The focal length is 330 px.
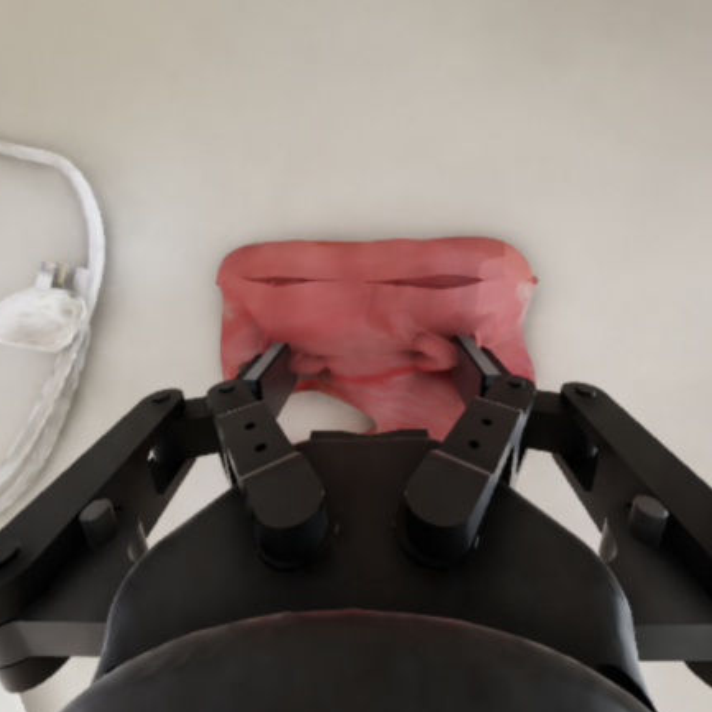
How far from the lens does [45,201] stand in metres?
0.18

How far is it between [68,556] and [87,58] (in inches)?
9.29

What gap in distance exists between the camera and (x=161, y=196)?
17.2cm

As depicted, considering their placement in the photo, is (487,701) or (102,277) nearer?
(487,701)

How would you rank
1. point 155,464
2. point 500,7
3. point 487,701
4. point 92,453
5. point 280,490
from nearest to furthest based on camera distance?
point 487,701 → point 280,490 → point 92,453 → point 155,464 → point 500,7

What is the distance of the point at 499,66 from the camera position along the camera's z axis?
0.14m

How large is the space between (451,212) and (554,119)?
2.83 inches

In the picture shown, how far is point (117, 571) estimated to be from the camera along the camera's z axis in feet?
0.24

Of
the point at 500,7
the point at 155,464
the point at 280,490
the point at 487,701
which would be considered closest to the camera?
the point at 487,701

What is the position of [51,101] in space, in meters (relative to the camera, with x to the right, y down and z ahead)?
(-0.165, -0.142, 0.167)

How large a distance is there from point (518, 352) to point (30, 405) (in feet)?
0.86

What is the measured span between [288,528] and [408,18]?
0.22m

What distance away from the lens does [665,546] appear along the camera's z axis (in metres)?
0.07

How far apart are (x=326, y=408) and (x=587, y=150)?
191mm

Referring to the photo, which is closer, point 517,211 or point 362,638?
point 362,638

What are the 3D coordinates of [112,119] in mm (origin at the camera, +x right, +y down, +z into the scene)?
(-131, -131, 166)

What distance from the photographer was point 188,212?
172mm

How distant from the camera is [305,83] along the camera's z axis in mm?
154

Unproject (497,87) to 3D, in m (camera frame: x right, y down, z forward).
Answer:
(0.074, -0.141, 0.147)

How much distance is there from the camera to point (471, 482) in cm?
6.5

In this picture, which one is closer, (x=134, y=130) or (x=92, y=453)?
(x=92, y=453)

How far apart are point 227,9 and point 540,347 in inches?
9.63

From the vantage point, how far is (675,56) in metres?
0.14
